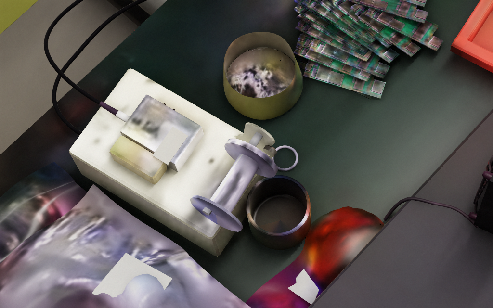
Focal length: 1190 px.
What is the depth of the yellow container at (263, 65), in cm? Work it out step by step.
Real size ≈ 9.0 cm
Edge pixels: (263, 31), (263, 119)
Size in the image = 119 - 31 = 88 px
Depth = focal length × real size / size in the image = 1190 × 9.0 / 88 = 121.7 cm
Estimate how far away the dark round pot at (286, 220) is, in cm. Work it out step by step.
Real size ≈ 6.1 cm
Edge pixels: (247, 219), (310, 205)
Size in the image = √((310 - 247)² + (219 - 205)²) = 65 px
Depth = focal length × real size / size in the image = 1190 × 6.1 / 65 = 111.7 cm
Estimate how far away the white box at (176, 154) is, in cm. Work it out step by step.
Real size ≈ 11.7 cm
Edge pixels: (142, 211), (204, 110)
Size in the image = √((204 - 142)² + (211 - 110)²) = 119 px
Depth = focal length × real size / size in the image = 1190 × 11.7 / 119 = 117.0 cm
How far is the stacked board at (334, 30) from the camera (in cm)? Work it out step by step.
Real size ≈ 8.4 cm
Edge pixels: (295, 6), (361, 47)
Size in the image = √((361 - 295)² + (47 - 6)²) = 78 px
Depth = focal length × real size / size in the image = 1190 × 8.4 / 78 = 128.2 cm
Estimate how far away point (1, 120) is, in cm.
203.3
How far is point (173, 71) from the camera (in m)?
1.251
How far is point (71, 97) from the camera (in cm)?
124.8
